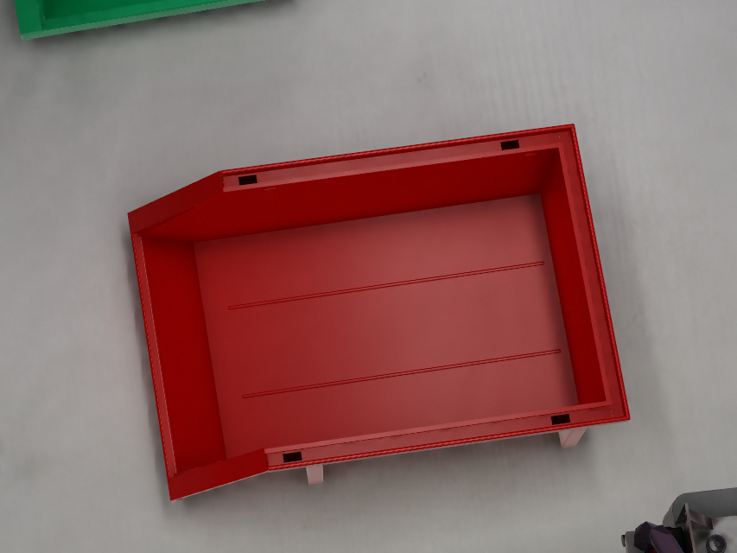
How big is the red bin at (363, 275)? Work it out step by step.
Actual size ≈ 18.9 cm
Opposite edges: (146, 344), (603, 278)
Size in pixels = sqrt((603 - 146)^2 + (344 - 278)^2) = 462 px
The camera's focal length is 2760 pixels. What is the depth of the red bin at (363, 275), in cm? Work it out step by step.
Depth = focal length * actual size / size in pixels = 2760 * 18.9 / 462 = 112.9 cm
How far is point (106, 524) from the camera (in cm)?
113.4
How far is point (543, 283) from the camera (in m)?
1.154
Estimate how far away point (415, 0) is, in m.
1.184
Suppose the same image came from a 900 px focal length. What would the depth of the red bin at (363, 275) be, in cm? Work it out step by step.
Depth = focal length * actual size / size in pixels = 900 * 18.9 / 462 = 36.8 cm
